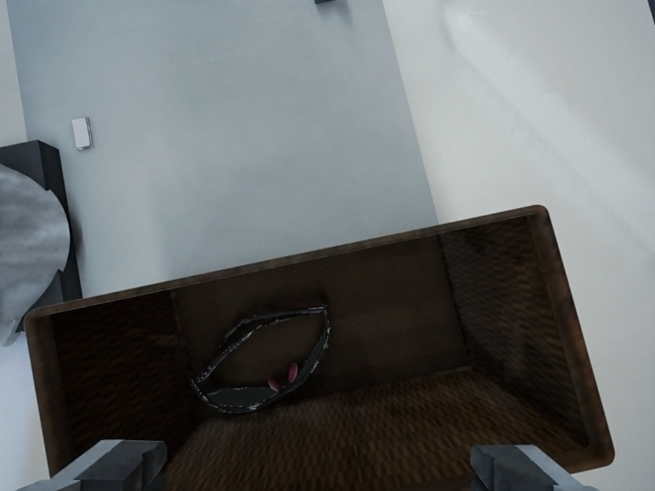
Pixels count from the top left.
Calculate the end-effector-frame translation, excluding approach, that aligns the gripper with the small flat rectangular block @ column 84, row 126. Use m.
left: 0.238 m; up: 0.193 m
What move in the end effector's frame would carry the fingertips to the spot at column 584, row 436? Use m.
right: 0.138 m; down: 0.037 m; forward: 0.087 m
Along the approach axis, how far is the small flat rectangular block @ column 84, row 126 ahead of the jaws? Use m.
approx. 0.218 m
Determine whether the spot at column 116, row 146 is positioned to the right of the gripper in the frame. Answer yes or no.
no
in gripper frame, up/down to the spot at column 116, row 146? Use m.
up: 0.174 m
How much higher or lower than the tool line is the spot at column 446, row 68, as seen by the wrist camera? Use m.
up: 0.263 m
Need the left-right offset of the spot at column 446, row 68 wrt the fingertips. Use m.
right: 0.130 m
